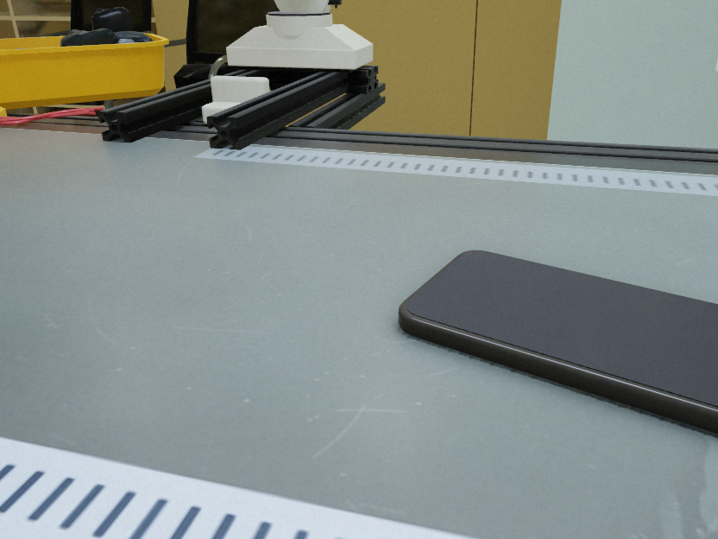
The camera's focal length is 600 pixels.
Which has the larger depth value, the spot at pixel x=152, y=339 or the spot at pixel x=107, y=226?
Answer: spot at pixel x=107, y=226
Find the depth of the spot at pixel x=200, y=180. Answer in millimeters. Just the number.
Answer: 460
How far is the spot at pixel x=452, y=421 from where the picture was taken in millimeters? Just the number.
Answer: 210
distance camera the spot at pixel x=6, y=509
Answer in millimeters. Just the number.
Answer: 183
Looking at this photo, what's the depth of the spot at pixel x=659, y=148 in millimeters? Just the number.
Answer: 534
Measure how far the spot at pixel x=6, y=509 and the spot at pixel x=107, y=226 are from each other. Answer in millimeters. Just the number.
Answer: 225
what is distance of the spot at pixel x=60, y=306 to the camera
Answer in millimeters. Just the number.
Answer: 291
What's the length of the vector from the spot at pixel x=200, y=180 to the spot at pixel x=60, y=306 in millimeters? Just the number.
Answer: 190
